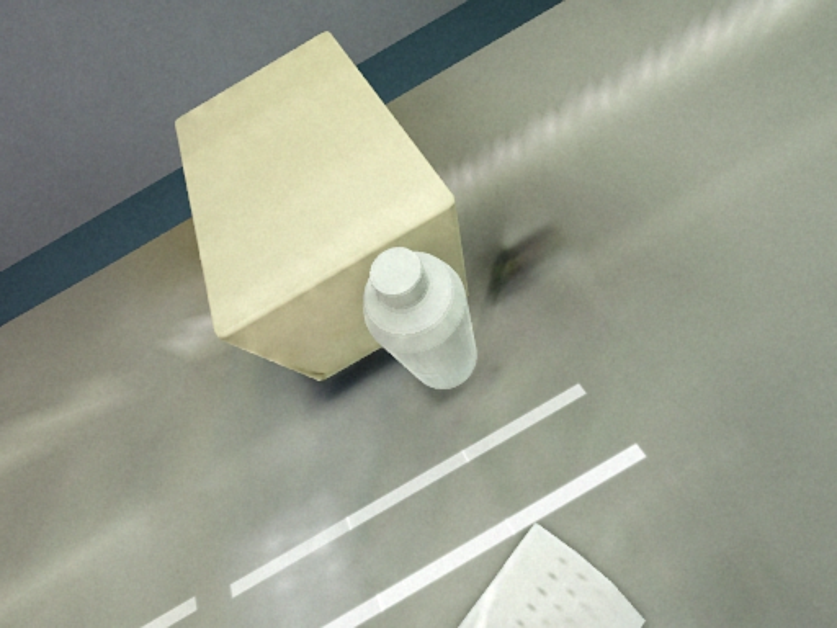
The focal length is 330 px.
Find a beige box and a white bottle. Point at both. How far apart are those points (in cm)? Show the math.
Beige box: pixel (288, 237), depth ≈ 25.8 cm
White bottle: pixel (411, 337), depth ≈ 20.3 cm
Offset across the image ≈ 12.2 cm
Depth offset = 25.8 − 20.3 = 5.5 cm
Total distance = √(offset across the image² + depth offset²) = √(12.2² + 5.5²) = 13.4 cm
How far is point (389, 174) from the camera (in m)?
0.258
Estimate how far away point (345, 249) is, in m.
0.240
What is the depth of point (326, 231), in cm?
25.1
